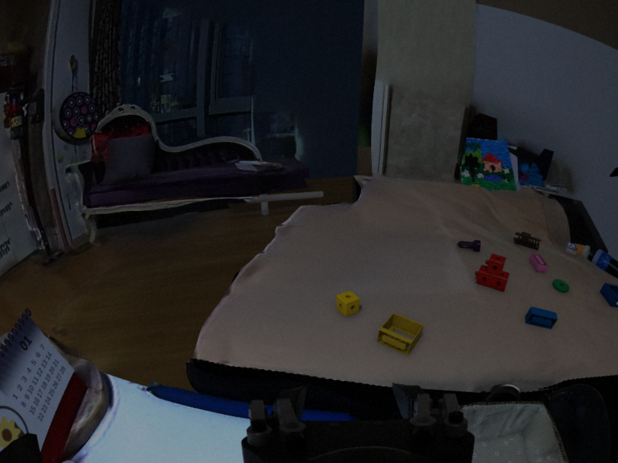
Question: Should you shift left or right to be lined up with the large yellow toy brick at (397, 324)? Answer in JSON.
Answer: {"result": "right"}

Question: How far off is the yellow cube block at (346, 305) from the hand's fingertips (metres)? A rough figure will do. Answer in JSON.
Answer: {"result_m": 0.39}

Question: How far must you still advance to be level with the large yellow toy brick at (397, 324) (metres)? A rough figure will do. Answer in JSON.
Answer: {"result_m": 0.37}

